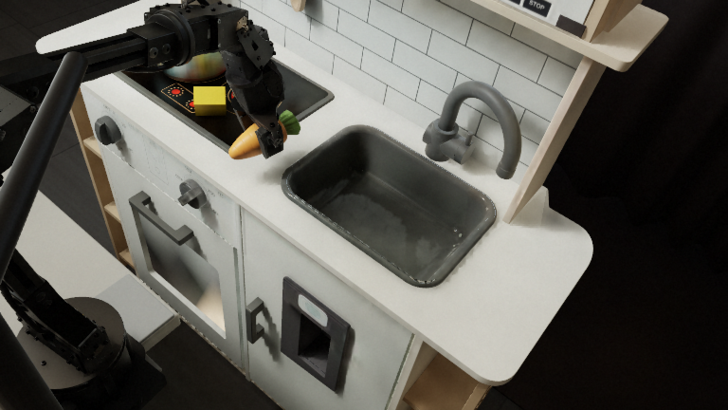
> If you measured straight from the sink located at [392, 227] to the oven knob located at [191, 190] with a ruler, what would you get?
roughly 26.8 centimeters
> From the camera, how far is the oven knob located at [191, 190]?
roughly 73.8 centimeters
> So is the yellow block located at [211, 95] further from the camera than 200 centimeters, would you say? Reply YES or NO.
NO
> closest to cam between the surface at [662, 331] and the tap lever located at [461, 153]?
the tap lever located at [461, 153]
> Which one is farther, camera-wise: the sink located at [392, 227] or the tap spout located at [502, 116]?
the sink
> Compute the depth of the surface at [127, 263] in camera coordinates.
roughly 120.1 centimeters
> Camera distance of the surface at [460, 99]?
roughly 68.6 centimeters
